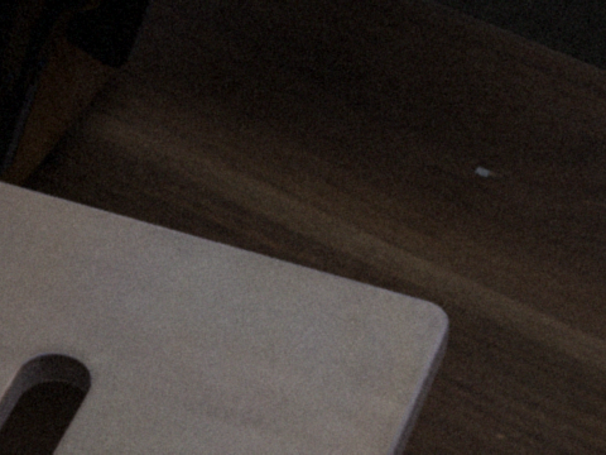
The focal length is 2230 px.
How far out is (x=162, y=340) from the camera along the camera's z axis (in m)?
0.489

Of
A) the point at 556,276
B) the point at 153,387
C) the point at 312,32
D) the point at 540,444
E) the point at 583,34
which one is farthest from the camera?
the point at 583,34

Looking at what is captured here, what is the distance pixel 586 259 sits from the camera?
66.8 centimetres

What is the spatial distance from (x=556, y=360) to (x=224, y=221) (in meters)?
0.110

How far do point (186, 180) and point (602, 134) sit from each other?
134 millimetres

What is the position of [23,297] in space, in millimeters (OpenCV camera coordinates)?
(-62, 16, 497)

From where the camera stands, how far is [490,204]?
0.684m

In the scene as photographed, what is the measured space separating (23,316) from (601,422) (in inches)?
7.79

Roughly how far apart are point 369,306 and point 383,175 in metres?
0.196

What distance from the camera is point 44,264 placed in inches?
19.86

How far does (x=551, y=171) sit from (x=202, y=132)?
0.110 meters

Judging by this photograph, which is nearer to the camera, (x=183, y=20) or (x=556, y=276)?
(x=556, y=276)

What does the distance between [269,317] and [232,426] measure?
0.032 metres

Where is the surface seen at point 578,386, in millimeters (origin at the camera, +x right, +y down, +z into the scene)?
(78, 45, 632)

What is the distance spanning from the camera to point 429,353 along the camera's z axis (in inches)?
19.25

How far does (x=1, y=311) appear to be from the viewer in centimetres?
49.4

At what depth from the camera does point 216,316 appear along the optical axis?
0.495 m

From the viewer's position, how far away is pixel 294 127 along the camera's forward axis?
706mm

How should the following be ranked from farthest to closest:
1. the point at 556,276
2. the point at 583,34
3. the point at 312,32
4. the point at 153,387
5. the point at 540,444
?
1. the point at 583,34
2. the point at 312,32
3. the point at 556,276
4. the point at 540,444
5. the point at 153,387

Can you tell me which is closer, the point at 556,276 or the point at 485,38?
the point at 556,276

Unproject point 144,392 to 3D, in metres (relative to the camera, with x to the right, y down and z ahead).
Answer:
(-0.034, 0.035, 0.478)

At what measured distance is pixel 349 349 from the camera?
489 mm

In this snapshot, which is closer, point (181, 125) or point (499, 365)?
point (499, 365)
